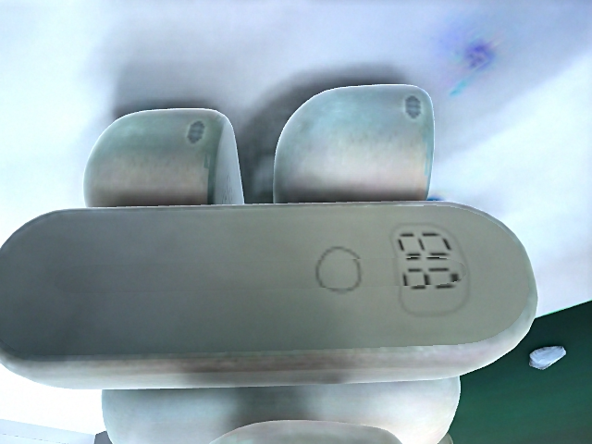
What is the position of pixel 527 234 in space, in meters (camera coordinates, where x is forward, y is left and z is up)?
(0.194, -0.086, -0.005)

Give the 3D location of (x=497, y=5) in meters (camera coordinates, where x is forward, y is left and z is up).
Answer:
(0.118, -0.045, 0.049)

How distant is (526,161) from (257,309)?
10.6cm

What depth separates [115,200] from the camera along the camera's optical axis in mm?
122

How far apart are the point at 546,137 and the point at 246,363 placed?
112 mm

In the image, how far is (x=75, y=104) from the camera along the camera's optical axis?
0.14 metres

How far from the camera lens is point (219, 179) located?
0.13m

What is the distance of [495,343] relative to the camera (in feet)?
0.32

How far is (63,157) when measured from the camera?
155 mm

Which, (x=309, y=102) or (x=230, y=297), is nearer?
(x=230, y=297)

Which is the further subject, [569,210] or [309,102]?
[569,210]

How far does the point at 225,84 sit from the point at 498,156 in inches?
3.33

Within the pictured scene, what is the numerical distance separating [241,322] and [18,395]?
1.002 ft

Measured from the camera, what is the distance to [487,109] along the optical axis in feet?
0.47

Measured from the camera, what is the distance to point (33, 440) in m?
0.44

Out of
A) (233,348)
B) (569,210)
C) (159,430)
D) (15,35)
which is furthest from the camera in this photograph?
(569,210)

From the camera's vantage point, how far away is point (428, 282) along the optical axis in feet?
0.33
